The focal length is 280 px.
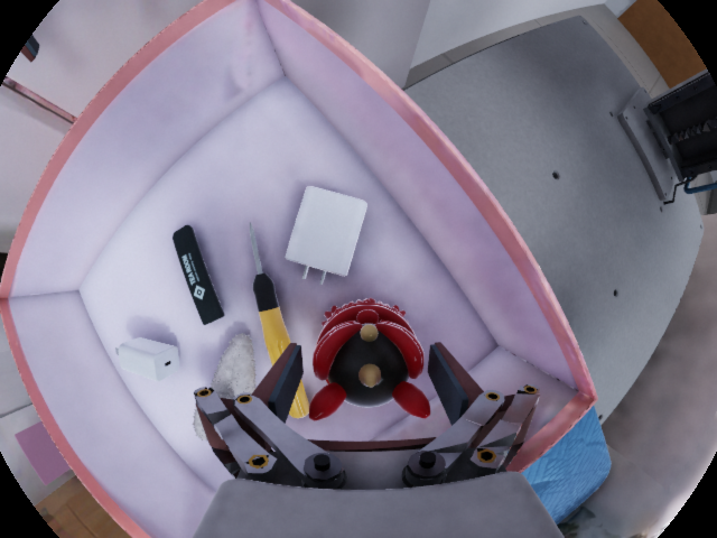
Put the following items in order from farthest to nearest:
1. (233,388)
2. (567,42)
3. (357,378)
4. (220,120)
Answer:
(567,42), (220,120), (233,388), (357,378)

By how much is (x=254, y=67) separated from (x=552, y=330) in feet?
0.87

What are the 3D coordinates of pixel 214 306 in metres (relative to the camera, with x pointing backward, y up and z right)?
(-0.190, -0.029, -0.110)

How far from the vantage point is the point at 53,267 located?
0.15m

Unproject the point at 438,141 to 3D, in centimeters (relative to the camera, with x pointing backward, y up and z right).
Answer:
(-9.3, 4.7, 3.0)

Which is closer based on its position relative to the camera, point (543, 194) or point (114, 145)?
point (114, 145)

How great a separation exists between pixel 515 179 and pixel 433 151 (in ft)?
0.73

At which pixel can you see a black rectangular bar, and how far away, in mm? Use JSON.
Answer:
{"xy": [194, 256], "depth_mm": 189}

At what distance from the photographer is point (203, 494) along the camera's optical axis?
0.19m

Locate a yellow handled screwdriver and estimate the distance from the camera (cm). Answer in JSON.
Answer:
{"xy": [269, 315], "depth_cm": 18.5}

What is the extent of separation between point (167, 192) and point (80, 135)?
0.354 feet

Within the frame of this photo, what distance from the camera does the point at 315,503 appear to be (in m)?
0.04

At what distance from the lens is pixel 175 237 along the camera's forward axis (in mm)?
189

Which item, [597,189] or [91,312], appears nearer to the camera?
[91,312]

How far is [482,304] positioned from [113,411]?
349 millimetres

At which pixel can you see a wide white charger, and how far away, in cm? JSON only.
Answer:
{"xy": [325, 244], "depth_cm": 17.5}

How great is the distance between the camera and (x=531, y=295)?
0.10 metres

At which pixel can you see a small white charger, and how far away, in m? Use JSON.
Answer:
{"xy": [138, 351], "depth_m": 0.167}

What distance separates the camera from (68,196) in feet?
0.41

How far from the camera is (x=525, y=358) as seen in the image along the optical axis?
0.16 meters

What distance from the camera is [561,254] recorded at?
0.26 m
